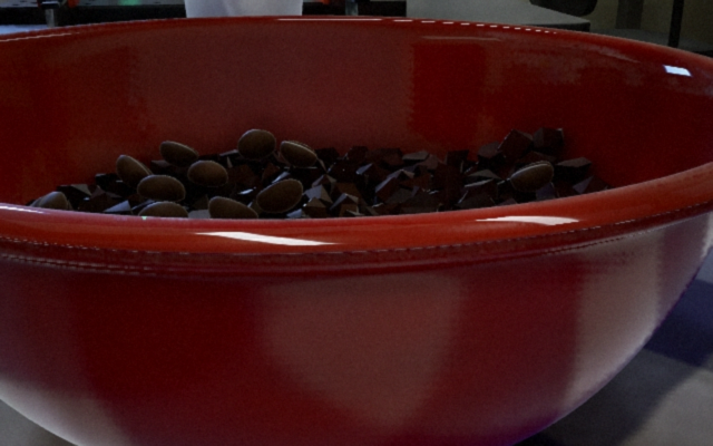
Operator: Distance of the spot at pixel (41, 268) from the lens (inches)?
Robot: 3.1 in from the camera.
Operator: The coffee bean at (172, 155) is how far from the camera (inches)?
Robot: The camera is 7.5 in from the coffee bean at (172, 155).
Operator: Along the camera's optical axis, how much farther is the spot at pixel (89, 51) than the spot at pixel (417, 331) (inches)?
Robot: It's 4.3 in deeper.
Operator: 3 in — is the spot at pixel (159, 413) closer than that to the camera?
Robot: No
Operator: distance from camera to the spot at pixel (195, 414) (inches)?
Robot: Its depth is about 3.5 in.
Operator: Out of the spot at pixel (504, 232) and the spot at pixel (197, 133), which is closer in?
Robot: The nearer one is the spot at pixel (504, 232).
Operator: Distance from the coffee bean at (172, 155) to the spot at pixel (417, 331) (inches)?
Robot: roughly 4.8 in
